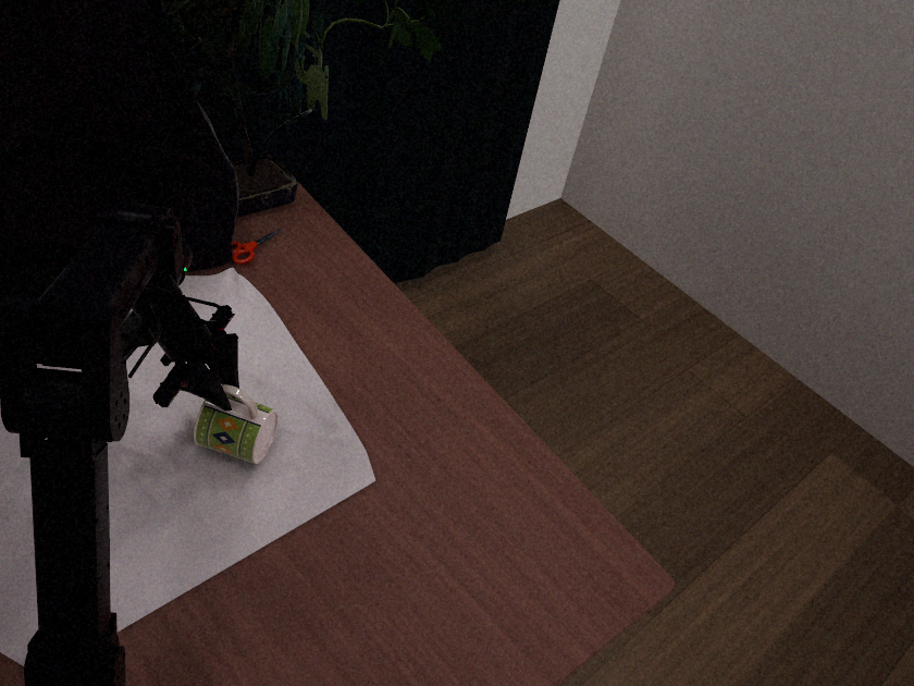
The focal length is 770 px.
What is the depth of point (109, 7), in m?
0.977
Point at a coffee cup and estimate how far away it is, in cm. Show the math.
Position in the image: (247, 443)
Edge pixels: (199, 410), (275, 435)
Apparent size = sqrt((275 - 199)**2 + (435 - 410)**2) = 80 px
Physical size ~ 11.1 cm
Depth = focal length * physical size / apparent size = 770 * 11.1 / 80 = 106.8 cm
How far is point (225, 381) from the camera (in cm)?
99.4
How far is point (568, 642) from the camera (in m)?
0.982
